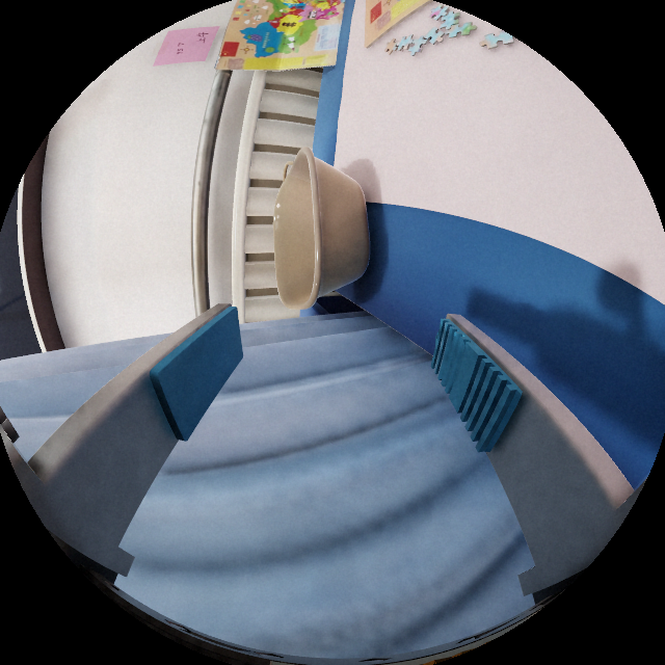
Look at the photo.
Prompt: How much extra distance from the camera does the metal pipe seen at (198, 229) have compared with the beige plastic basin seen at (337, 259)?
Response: 0.165 meters.

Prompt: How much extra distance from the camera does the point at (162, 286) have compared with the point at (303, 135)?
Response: 0.069 meters.

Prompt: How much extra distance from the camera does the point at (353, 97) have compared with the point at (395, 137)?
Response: 0.044 meters.

